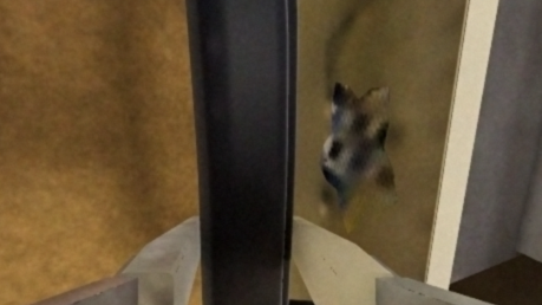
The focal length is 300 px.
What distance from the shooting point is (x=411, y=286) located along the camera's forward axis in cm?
7.1

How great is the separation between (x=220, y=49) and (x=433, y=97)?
81mm

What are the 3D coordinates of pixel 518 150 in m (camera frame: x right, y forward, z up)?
(0.204, 0.281, 0.004)

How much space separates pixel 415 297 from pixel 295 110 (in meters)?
0.07

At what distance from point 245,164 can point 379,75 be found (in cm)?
7.7

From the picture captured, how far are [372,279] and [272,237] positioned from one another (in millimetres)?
42

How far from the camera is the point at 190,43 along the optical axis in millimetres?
94

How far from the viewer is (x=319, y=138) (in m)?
0.18

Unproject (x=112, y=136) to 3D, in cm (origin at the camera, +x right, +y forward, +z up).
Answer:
(-12.3, 21.9, 1.3)

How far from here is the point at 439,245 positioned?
5.18 inches

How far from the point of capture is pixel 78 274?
0.24 metres

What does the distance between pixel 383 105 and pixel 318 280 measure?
80mm

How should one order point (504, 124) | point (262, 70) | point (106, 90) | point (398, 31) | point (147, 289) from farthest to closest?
1. point (504, 124)
2. point (106, 90)
3. point (398, 31)
4. point (262, 70)
5. point (147, 289)

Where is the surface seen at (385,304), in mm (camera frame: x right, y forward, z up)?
(25, 73, -33)

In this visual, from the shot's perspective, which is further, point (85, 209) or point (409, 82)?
point (85, 209)

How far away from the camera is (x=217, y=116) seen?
8.9cm

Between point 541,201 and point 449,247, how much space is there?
0.23m

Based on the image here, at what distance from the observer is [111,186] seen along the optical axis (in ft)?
0.75

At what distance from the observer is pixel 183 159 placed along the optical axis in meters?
0.25

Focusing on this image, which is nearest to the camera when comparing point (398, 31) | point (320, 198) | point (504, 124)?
point (398, 31)

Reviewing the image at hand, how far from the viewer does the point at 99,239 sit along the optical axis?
23.6cm

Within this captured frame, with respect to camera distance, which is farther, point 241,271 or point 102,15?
point 102,15

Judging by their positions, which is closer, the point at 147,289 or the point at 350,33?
the point at 147,289
